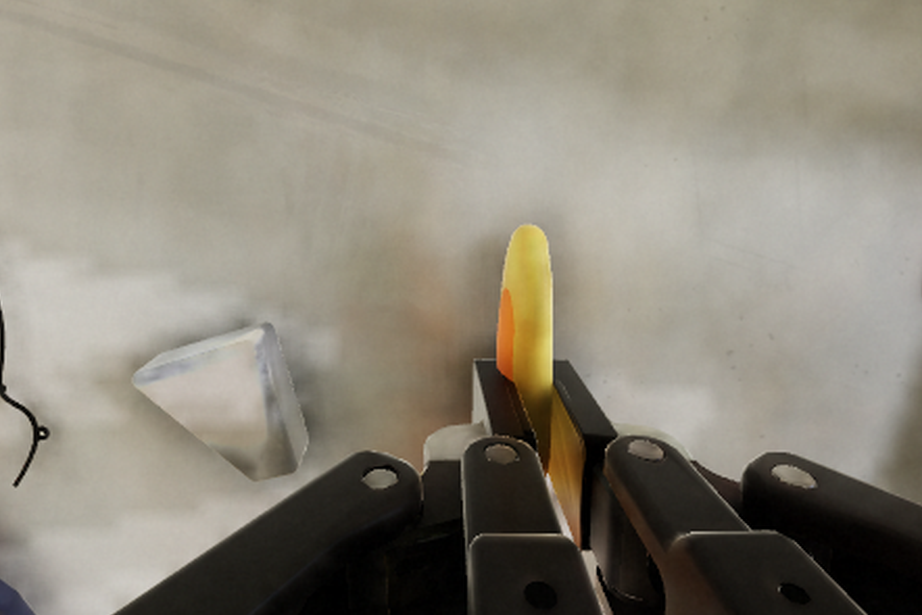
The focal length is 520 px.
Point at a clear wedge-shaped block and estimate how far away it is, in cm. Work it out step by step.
Pixel: (213, 401)
Opposite edges: (199, 341), (240, 473)
Apparent size = √((240 − 199)² + (473 − 341)²) = 138 px
Real size ≈ 3.1 cm
Depth = focal length × real size / apparent size = 520 × 3.1 / 138 = 11.7 cm
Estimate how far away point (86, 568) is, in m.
0.140
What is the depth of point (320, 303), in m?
0.128
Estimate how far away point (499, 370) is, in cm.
11.5
